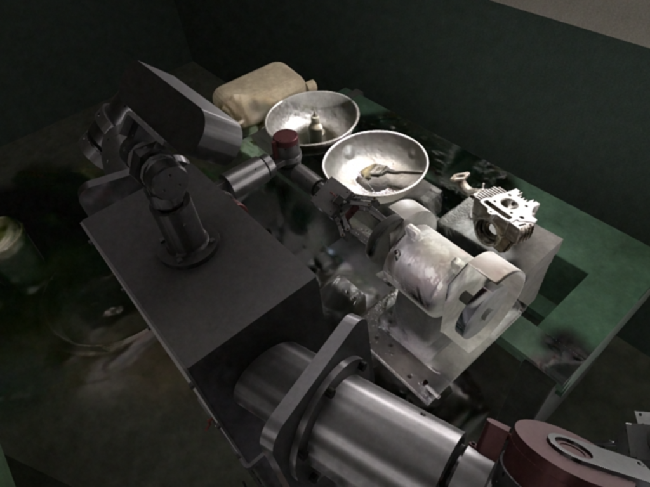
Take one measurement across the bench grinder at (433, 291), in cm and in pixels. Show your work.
Real span ≈ 27.6 cm
Opposite edges: (385, 260), (493, 330)
Apparent span = sqrt((493 - 385)^2 + (330 - 260)^2) = 129 px
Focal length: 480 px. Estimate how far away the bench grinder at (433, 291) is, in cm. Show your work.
Depth = focal length * real span / apparent span = 480 * 27.6 / 129 = 102.7 cm
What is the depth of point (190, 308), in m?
0.492
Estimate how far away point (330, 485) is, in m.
1.168
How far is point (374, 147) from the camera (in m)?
1.556
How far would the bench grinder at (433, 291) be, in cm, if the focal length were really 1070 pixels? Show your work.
Depth = focal length * real span / apparent span = 1070 * 27.6 / 129 = 228.9 cm
